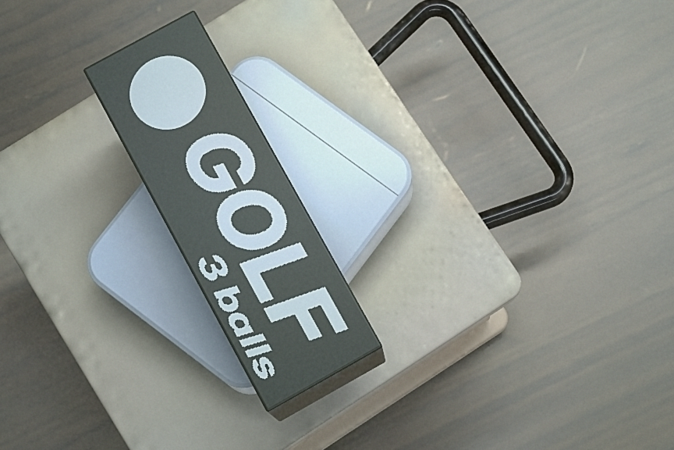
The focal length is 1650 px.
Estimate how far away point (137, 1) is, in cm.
73.9
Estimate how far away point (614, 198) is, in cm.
71.4
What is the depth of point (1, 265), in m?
0.71
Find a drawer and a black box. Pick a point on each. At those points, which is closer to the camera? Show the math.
Drawer: at (459, 24), depth: about 68.3 cm
Black box: at (191, 187), depth: about 53.2 cm
Depths: 53.2 < 68.3
Closer: black box
